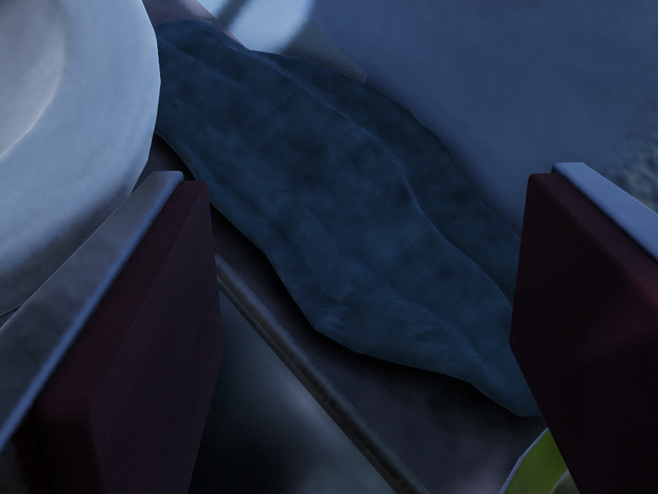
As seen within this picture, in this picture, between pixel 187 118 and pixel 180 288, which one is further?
pixel 187 118

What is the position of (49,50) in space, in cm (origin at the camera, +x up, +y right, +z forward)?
(2.5, -3.5, 8.1)

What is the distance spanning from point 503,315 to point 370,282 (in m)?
0.027

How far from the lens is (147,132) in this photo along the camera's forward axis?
2.91 inches

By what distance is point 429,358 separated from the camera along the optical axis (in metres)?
0.118

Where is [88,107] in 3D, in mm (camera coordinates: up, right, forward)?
(15, -26, 70)

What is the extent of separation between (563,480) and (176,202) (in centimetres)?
7.0

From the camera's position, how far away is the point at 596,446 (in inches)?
2.18

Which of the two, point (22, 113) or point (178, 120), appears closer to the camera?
point (22, 113)

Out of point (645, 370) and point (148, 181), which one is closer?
point (645, 370)

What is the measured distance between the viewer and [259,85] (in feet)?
0.464

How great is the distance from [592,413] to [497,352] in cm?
6.5

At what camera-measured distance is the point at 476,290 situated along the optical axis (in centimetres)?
12.5

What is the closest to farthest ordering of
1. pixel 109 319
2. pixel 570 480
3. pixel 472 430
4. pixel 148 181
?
pixel 109 319 → pixel 148 181 → pixel 570 480 → pixel 472 430

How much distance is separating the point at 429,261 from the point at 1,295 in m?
0.082

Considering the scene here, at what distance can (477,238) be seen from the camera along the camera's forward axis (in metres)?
0.137

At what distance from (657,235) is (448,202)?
0.285ft

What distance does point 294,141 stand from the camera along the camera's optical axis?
135 mm

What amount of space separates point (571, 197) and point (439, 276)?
0.061 meters

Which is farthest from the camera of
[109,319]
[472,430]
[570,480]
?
[472,430]

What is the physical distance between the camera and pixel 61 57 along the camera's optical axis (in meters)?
0.077

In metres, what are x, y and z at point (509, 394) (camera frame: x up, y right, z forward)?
(-0.027, 0.033, 0.118)

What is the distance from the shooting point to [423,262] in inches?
4.93
